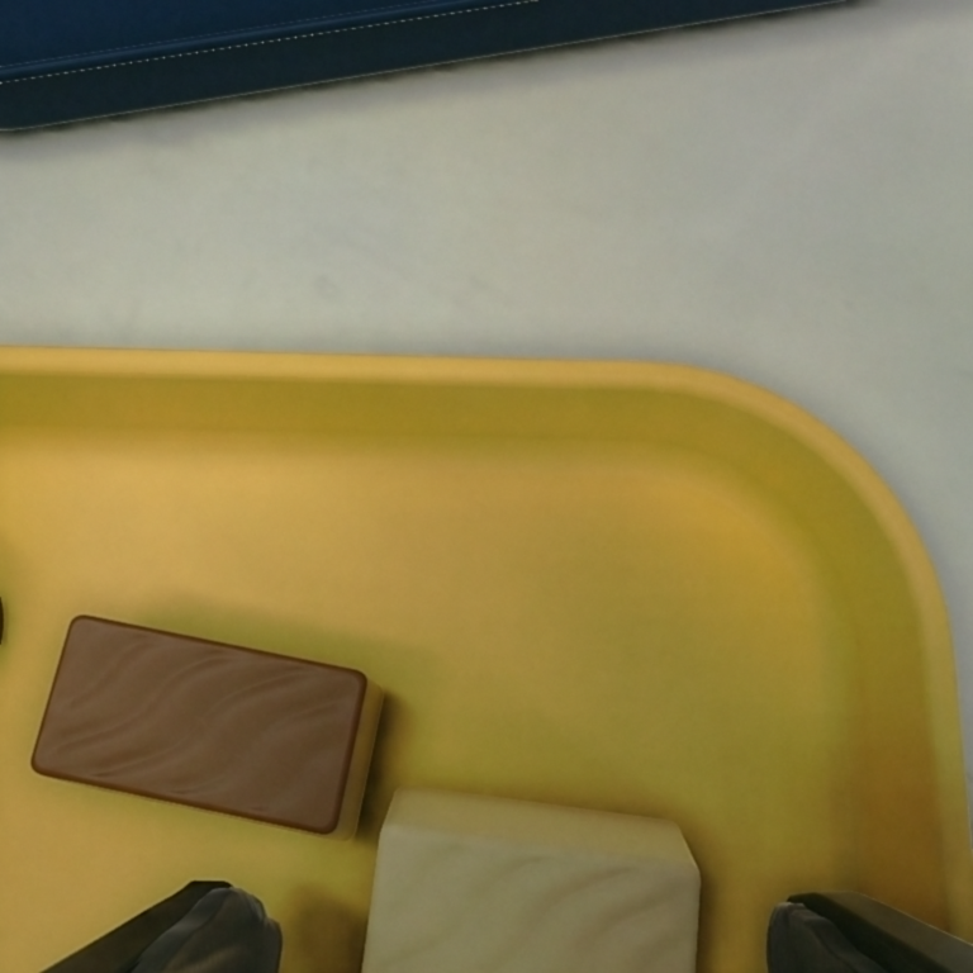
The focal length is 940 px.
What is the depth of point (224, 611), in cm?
12.2
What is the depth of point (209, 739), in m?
0.101
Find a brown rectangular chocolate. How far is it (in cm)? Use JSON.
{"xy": [314, 736], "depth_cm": 10.2}
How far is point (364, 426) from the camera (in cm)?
12.3
